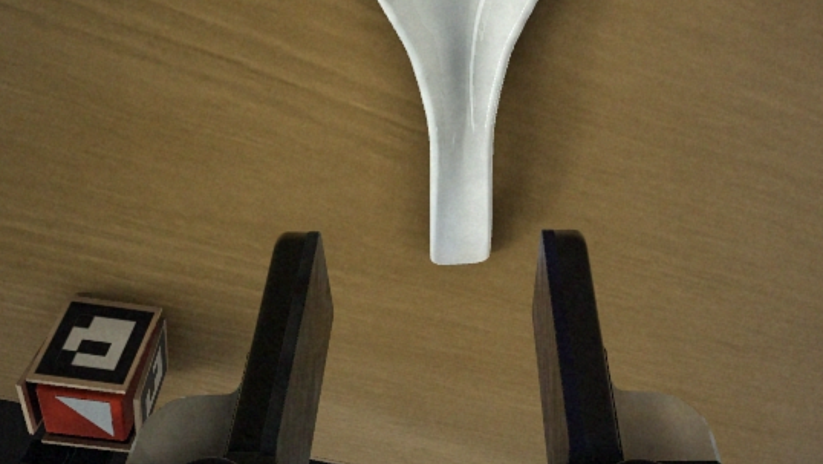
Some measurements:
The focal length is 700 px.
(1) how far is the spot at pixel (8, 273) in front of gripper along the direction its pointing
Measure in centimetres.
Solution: 6.1 centimetres ahead.
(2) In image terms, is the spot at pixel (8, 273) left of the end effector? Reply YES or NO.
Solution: YES
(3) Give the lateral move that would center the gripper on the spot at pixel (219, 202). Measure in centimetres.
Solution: Approximately 6.1 centimetres left.
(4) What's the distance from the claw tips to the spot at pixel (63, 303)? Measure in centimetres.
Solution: I'd put it at 16.0 centimetres.
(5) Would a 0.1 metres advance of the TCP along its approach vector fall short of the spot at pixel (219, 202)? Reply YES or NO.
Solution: NO
